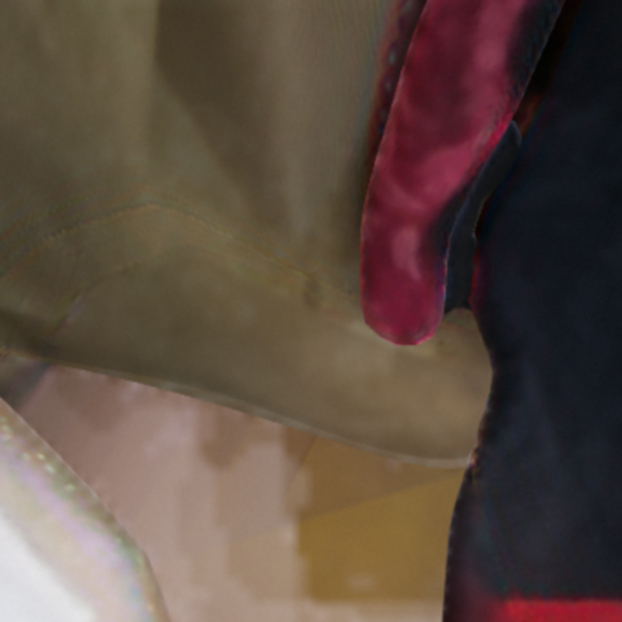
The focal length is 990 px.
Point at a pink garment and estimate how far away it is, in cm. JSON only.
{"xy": [438, 164], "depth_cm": 21.0}
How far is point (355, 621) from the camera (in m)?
0.358
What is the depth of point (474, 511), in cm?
23.8
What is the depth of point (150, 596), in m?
0.148
